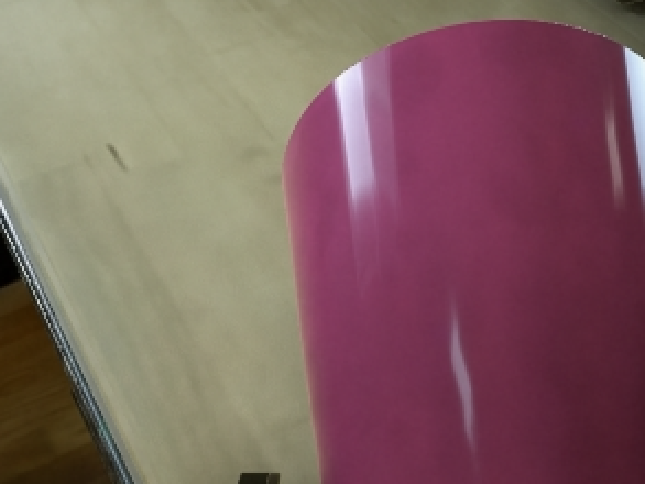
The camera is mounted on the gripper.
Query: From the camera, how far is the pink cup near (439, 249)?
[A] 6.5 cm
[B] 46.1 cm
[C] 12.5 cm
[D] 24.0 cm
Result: C
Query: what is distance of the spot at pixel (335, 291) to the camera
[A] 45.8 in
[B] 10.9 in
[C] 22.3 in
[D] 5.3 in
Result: D
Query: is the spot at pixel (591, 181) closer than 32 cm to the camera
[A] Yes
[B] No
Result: A
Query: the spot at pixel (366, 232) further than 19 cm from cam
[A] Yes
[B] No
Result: B
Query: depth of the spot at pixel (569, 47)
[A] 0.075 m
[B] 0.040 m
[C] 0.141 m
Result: C
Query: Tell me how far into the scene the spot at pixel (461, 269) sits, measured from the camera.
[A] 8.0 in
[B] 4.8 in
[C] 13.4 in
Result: B
